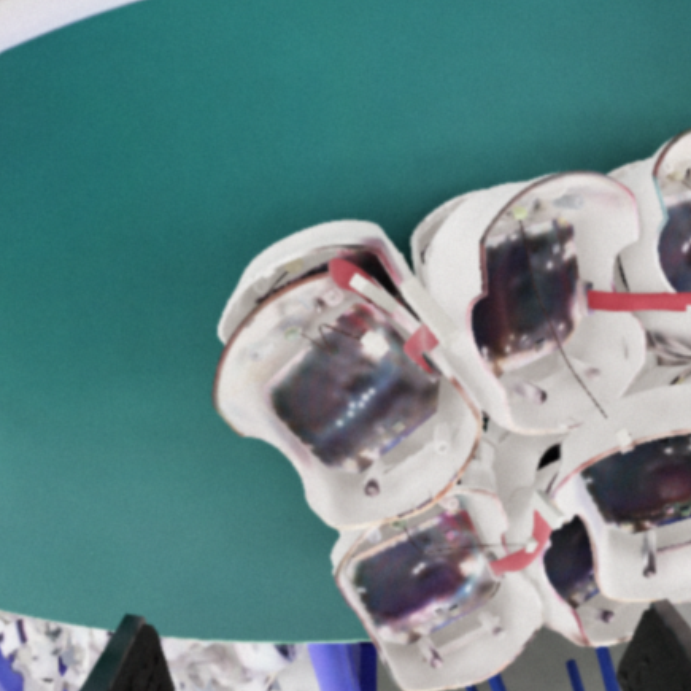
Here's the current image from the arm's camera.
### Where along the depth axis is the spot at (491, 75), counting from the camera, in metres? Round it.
0.22 metres

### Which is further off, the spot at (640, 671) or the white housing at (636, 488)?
the white housing at (636, 488)

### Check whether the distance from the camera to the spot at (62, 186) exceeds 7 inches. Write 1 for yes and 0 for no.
1

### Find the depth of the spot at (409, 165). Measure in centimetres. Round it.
23 centimetres

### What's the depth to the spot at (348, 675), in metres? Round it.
0.44 metres

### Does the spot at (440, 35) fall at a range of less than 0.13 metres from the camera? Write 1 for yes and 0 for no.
0

